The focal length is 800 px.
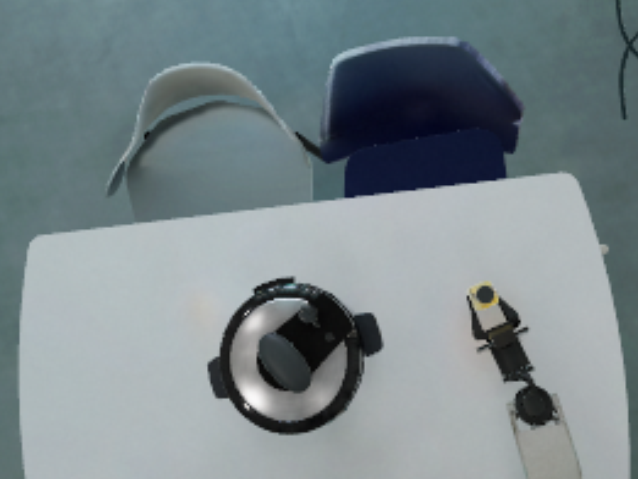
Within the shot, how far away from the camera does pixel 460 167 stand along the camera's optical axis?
6.441 feet

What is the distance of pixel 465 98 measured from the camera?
196.8 centimetres

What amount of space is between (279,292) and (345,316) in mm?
125

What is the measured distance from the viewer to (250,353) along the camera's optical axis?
1440mm

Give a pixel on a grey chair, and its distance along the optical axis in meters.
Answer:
(206, 147), 2.053 meters

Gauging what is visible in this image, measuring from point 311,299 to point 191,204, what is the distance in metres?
0.71

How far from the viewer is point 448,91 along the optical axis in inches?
77.75

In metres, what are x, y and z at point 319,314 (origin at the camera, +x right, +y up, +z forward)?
(0.000, -0.125, 1.425)

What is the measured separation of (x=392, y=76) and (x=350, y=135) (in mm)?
229

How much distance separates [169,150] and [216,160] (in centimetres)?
12.7

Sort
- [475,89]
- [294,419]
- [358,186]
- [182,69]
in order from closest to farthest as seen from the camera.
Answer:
[294,419] → [182,69] → [475,89] → [358,186]

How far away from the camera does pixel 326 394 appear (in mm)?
1423

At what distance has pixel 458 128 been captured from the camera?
2179 millimetres

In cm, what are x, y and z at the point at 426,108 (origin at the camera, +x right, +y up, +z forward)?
(28.9, 34.9, 212.6)

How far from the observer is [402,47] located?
1.72 meters

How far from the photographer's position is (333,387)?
1.42m

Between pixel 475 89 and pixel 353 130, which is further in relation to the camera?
pixel 353 130

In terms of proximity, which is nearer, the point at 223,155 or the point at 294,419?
the point at 294,419
